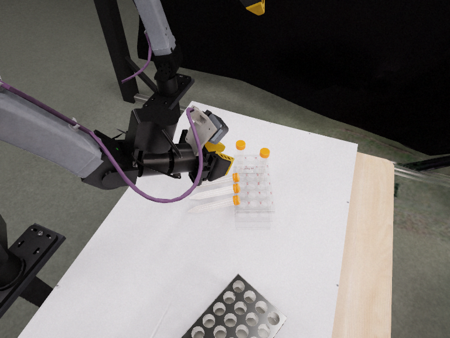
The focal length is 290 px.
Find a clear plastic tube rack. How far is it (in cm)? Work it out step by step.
Position in the image: (255, 195)
Edges: (252, 155), (255, 229)
Size in pixels = sqrt((255 - 252)^2 + (229 - 155)^2) = 74 px
True size: about 17.0 cm
Distance = focal length * true size / size in pixels = 290 * 17.0 / 74 = 66.6 cm
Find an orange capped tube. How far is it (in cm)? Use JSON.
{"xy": [225, 203], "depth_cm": 62.7}
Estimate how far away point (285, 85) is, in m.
1.66
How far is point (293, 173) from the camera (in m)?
0.73
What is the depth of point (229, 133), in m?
0.82
